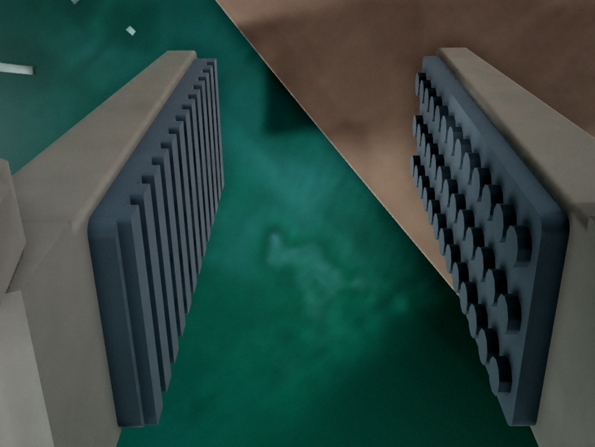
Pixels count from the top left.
Taking depth into account, what's the distance between the spot at 173,215 and the spot at 451,237?
1.2 inches
Distance of the spot at 375,78 from the lens?
4.4 inches
Which one is closer to the lens, the spot at 173,215 or the spot at 434,132, in this image?
The spot at 173,215
Distance of the spot at 447,232 relative to the spot at 375,78?
1.6 inches
